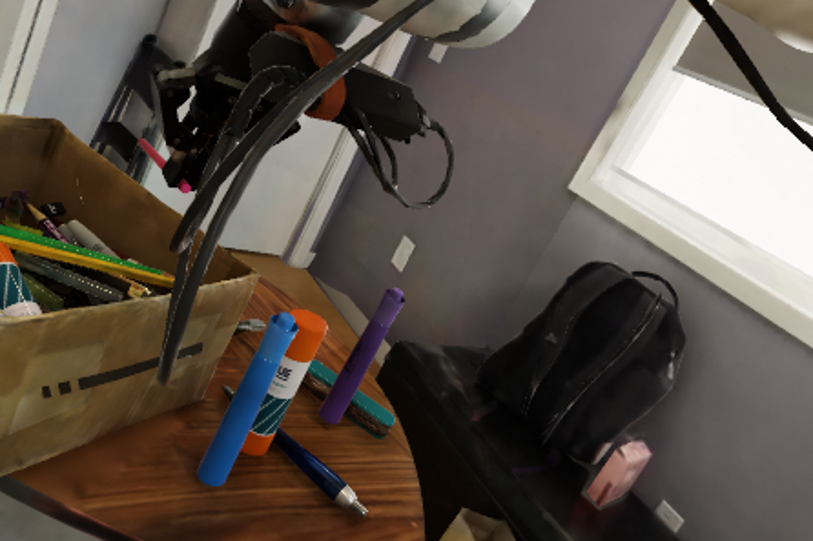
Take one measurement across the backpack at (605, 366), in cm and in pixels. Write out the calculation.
True size ~ 37.7 cm
Endpoints: (545, 306), (648, 409)
Size in pixels = sqrt((648 - 545)**2 + (409 - 306)**2) = 146 px
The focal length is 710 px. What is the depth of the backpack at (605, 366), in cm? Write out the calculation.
Distance from the camera = focal length * true size / size in pixels = 710 * 37.7 / 146 = 183.3 cm
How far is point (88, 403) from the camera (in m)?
0.391
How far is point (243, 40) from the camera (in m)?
0.493
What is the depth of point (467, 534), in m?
1.561
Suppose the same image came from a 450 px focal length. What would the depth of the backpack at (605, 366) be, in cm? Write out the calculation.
Distance from the camera = focal length * true size / size in pixels = 450 * 37.7 / 146 = 116.2 cm
